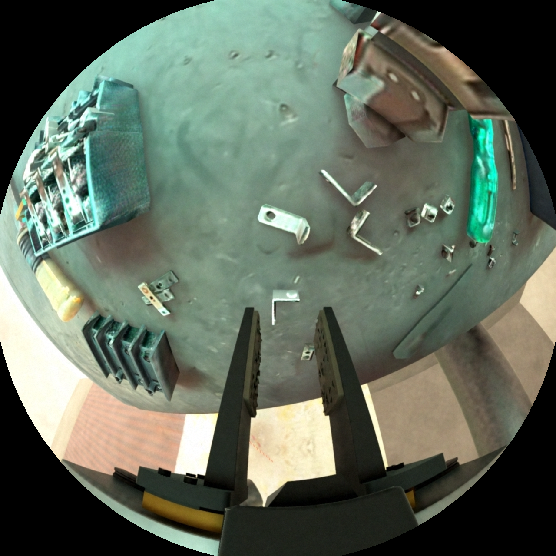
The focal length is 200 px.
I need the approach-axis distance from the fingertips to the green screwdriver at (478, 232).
Around 0.7 centimeters.

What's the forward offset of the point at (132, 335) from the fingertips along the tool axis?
Around 1.3 centimeters.

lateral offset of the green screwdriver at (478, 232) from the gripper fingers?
Right 11.8 centimeters.

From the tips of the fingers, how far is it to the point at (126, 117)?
Around 13.5 centimeters.

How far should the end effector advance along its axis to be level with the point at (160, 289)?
Around 2.2 centimeters.

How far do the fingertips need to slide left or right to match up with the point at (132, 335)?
Left 13.0 centimeters.

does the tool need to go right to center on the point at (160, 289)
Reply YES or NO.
NO.

